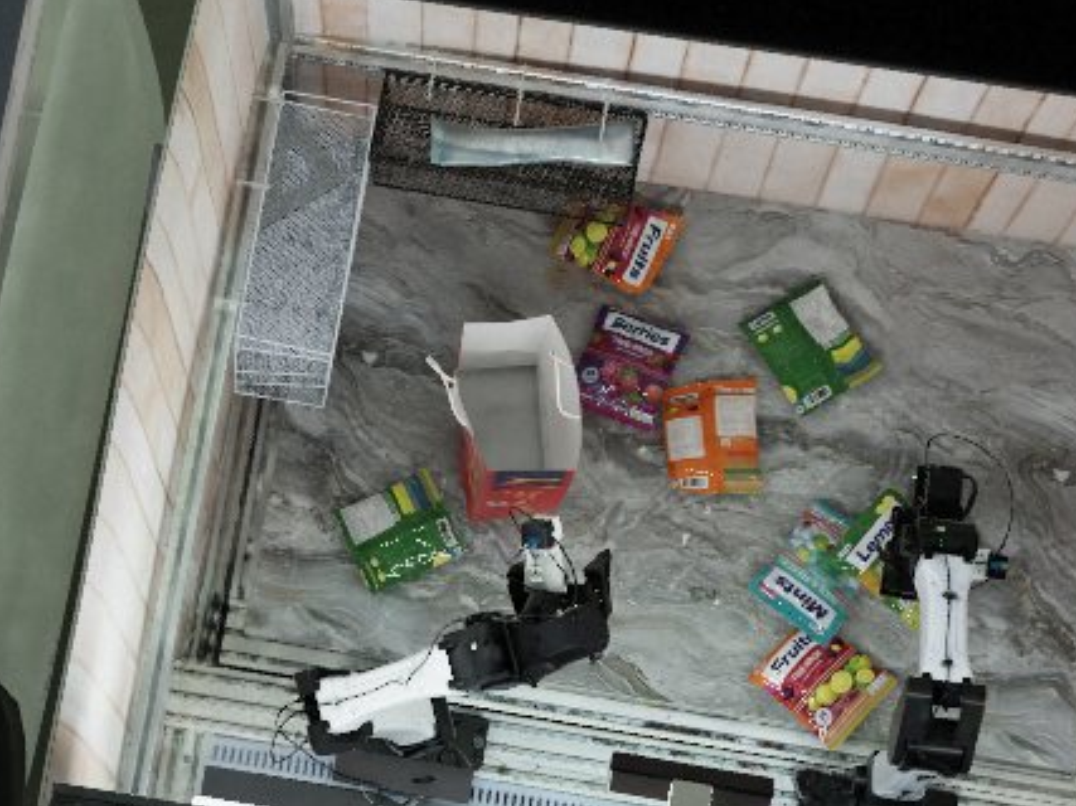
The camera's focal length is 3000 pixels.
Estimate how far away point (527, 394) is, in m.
4.016
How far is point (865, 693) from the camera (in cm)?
389.4
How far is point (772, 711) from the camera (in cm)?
392.0
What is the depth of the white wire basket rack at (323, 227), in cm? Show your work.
True span ≈ 12.4 cm
Opposite edges: (253, 239), (352, 258)
Span in pixels = sqrt((352 - 253)^2 + (258 - 239)^2) = 101 px
Depth = focal length * true span / span in pixels = 3000 * 12.4 / 101 = 368.3 cm
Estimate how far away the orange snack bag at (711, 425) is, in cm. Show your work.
True span ≈ 15.2 cm
Opposite edges: (709, 380), (715, 491)
Span in pixels = sqrt((715 - 709)^2 + (491 - 380)^2) = 111 px
Depth = focal length * true span / span in pixels = 3000 * 15.2 / 111 = 410.8 cm
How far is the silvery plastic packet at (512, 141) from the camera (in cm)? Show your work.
True span ≈ 25.1 cm
Opposite edges: (431, 141), (634, 143)
Span in pixels = sqrt((634 - 431)^2 + (143 - 141)^2) = 203 px
Depth = focal length * true span / span in pixels = 3000 * 25.1 / 203 = 370.9 cm
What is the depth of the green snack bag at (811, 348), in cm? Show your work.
True span ≈ 14.9 cm
Opposite edges: (779, 299), (841, 392)
Span in pixels = sqrt((841 - 779)^2 + (392 - 299)^2) = 112 px
Depth = focal length * true span / span in pixels = 3000 * 14.9 / 112 = 399.1 cm
